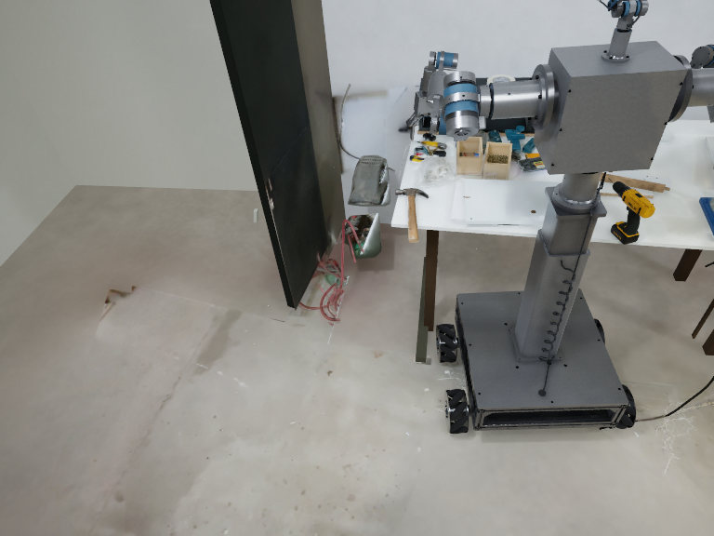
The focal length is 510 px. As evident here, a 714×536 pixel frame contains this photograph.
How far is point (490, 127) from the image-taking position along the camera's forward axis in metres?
2.288

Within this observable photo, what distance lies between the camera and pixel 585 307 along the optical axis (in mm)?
2192

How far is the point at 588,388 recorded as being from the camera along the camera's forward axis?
1912 mm

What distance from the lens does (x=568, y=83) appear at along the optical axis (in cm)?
122.1

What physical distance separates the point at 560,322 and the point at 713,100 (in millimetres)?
815

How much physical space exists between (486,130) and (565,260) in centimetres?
87.4

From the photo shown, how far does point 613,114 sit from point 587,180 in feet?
0.748

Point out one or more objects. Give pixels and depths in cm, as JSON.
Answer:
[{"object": "yellow cordless drill", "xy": [627, 236], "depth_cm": 170.5}, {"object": "white board", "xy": [458, 217], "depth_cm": 187.4}]

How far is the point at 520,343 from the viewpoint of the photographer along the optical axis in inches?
79.91

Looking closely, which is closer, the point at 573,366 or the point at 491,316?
the point at 573,366

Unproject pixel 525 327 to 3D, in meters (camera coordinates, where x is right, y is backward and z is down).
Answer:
(0.647, -1.936, 0.226)

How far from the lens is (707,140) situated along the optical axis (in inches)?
82.52

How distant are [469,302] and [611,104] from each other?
1159mm

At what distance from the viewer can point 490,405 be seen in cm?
189.2

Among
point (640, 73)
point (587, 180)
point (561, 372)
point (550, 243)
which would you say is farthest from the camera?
point (561, 372)

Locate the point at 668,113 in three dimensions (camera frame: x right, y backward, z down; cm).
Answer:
(78.2, -126.6, -38.6)

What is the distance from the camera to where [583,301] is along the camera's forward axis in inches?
87.20

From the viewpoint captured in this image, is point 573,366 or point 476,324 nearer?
point 573,366
